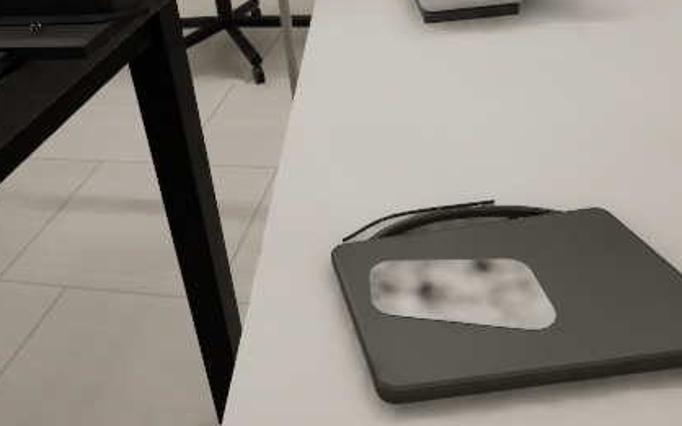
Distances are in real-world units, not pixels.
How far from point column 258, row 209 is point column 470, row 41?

1.18 meters

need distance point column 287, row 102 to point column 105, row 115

0.57 meters

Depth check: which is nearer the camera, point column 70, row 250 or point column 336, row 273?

Point column 336, row 273

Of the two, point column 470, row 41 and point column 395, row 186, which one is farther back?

Point column 470, row 41

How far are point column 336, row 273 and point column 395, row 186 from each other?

0.07 meters

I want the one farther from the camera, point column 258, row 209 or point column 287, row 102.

Point column 287, row 102

